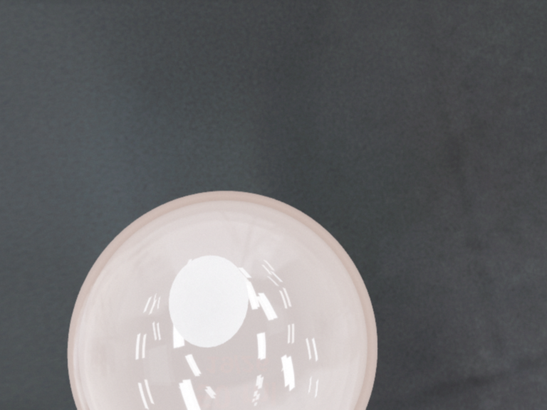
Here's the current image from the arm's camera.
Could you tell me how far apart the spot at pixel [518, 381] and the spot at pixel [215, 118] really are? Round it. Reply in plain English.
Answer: Estimated: 0.14m.
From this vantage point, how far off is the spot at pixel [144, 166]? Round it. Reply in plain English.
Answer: 0.17m from the camera.
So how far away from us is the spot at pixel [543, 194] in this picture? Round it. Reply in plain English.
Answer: Roughly 0.18m from the viewpoint.
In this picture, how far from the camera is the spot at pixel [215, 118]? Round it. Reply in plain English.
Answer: It's 0.17m away.
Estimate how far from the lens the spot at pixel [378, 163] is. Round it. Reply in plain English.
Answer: Its depth is about 0.18m.
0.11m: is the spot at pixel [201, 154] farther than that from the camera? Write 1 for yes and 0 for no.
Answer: 1
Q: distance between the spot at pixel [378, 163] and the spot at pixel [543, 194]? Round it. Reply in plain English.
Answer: They're about 0.06m apart.
